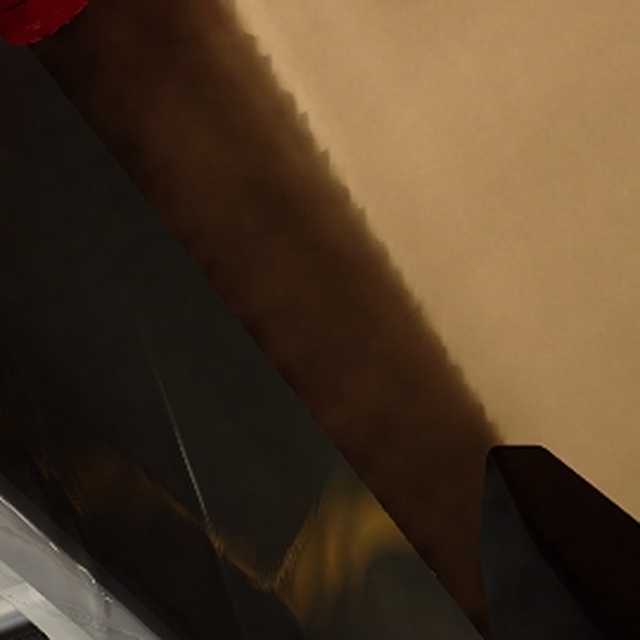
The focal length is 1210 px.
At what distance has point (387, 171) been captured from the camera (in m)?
0.329

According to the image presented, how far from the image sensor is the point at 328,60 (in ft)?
0.995

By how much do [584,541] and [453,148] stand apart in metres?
0.253

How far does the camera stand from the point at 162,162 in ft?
1.063

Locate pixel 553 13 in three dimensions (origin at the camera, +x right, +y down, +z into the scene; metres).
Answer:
(0.057, -0.076, 0.296)

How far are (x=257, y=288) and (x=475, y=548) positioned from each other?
0.155 meters

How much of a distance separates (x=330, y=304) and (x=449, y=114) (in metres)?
0.075

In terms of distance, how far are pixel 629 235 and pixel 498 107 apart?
62 mm

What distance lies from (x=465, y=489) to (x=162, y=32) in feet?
0.685

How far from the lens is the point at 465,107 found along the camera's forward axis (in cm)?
31.5

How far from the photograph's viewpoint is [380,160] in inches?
12.85

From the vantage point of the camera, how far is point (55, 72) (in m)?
0.302

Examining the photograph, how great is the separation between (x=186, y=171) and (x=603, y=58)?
0.371ft

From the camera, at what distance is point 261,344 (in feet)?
1.233

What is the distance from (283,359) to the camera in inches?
14.99

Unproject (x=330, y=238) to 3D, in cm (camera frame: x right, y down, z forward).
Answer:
(0.3, -2.3, 34.6)

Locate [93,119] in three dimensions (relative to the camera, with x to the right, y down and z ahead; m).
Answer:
(-0.060, -0.053, 0.313)

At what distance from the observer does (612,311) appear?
0.371m
